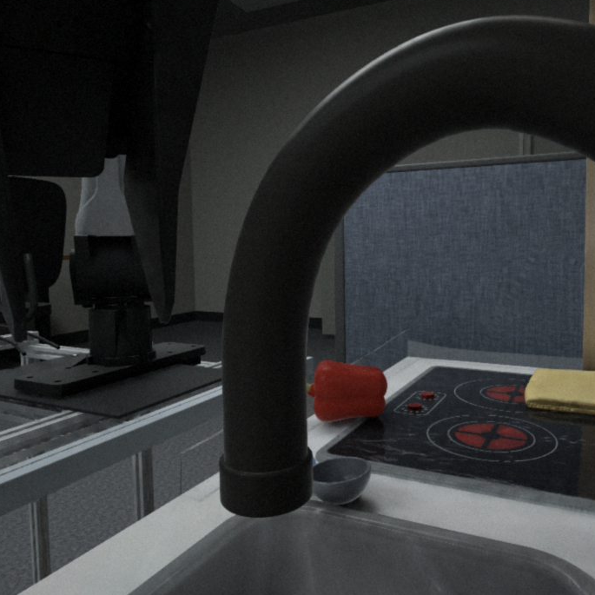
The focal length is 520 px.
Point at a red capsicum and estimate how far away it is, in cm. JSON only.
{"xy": [360, 392], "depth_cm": 40.8}
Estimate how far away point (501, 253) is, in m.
0.685
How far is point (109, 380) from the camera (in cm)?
52.4
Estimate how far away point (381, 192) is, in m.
0.750
